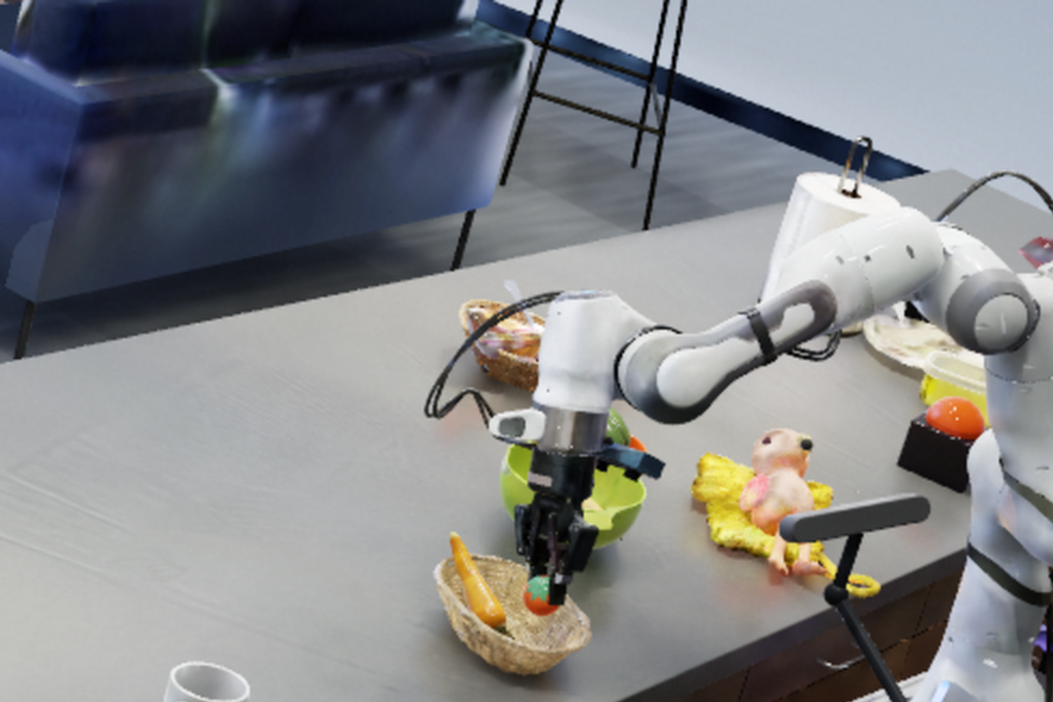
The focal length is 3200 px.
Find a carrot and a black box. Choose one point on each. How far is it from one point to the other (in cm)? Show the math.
Carrot: pixel (474, 595), depth ≈ 371.8 cm
Black box: pixel (944, 459), depth ≈ 462.0 cm
Offset in the image plane ≈ 63.5 cm
Depth offset = 462.0 - 371.8 = 90.2 cm
Distance = √(offset in the image plane² + depth offset²) = √(63.5² + 90.2²) = 110.3 cm
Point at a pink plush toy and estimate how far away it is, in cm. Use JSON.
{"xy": [787, 457], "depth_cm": 423.3}
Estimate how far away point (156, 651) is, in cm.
347.2
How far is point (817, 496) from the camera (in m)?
4.265
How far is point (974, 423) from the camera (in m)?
4.616
